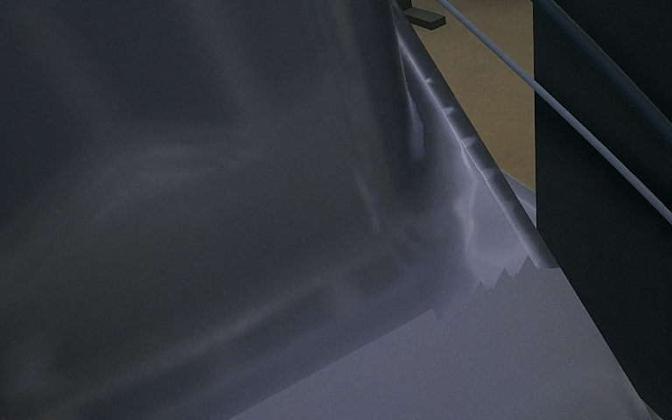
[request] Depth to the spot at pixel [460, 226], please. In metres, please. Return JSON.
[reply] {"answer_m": 0.128}
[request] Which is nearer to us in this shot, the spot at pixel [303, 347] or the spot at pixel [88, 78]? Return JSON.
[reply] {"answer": "spot at pixel [88, 78]"}
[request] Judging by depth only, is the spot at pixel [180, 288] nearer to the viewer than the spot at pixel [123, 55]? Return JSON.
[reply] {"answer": false}
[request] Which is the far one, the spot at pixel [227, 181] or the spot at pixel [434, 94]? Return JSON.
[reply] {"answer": "spot at pixel [434, 94]"}
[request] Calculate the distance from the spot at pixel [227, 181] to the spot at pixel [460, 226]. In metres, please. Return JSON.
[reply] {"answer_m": 0.068}
